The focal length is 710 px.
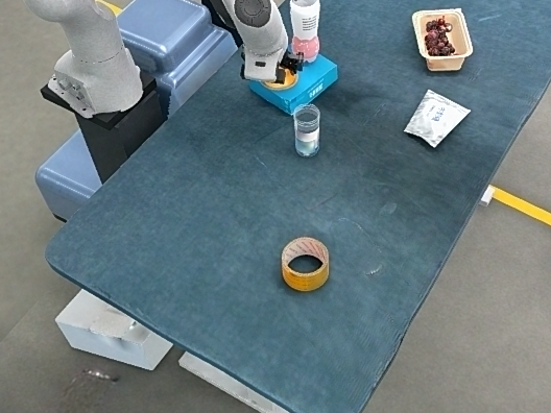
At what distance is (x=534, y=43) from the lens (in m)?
1.784

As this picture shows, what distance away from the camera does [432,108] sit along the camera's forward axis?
1612mm

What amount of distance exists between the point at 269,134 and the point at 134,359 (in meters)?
0.853

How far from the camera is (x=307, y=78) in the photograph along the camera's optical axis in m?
1.664

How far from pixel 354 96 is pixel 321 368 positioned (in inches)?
27.59

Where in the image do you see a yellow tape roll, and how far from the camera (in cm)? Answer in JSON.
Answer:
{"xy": [311, 281], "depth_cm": 135.5}

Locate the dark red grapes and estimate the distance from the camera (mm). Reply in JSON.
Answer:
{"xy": [437, 30], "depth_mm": 1747}

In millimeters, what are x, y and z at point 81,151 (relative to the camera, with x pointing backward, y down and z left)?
(-2221, -166, 583)

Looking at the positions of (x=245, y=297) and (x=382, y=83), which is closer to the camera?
(x=245, y=297)

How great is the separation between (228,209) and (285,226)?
13.0cm

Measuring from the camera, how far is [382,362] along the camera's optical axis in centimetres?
128.3

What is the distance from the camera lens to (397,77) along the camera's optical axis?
1728 millimetres

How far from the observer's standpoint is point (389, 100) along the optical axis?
1682mm

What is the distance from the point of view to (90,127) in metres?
1.746

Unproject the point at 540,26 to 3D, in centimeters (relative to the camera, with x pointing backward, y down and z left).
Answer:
(-182.2, -47.6, -69.8)

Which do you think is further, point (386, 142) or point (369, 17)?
point (369, 17)

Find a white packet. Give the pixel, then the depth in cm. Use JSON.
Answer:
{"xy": [431, 122], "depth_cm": 158.3}

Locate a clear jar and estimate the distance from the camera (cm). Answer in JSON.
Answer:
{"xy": [311, 145], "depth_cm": 155.3}

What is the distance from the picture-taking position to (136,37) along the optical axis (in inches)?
71.34

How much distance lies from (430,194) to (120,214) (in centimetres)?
65.5

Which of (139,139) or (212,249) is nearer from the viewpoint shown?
(212,249)
